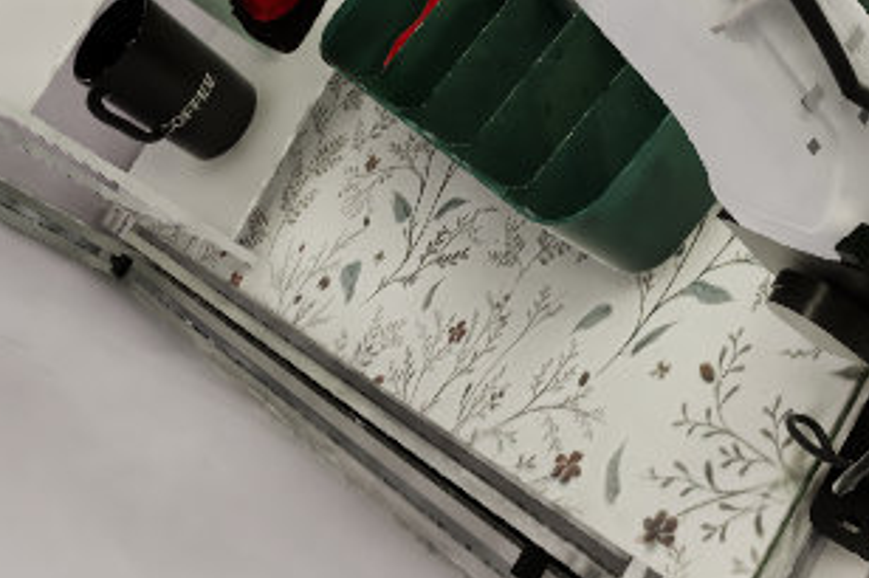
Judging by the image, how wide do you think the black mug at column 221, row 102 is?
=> About 9.2 cm.
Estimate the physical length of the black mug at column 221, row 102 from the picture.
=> About 13.5 cm.
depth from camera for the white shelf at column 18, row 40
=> About 67.1 cm.
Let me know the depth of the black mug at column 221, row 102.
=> About 75.7 cm.
